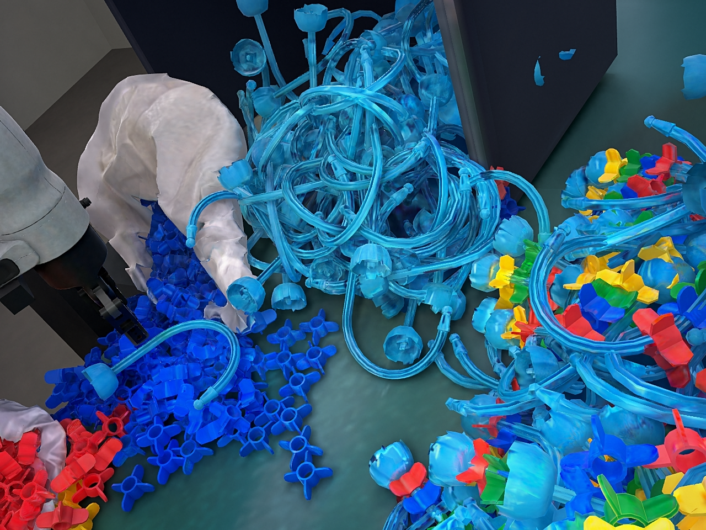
Is the red connector at (108, 446) at a shallower depth than the light blue toy at (402, 451)?

no

Tell which is farther away: the spot at pixel (83, 182) or the light blue tube at (105, 380).

the spot at pixel (83, 182)

If I drew a straight line from the light blue tube at (105, 380) to the blue connector at (324, 472), how long would it be? Give it in metres.

0.301 meters

Could you estimate how far the blue connector at (324, 472) is from the camera? Give it in metres.

0.709 meters

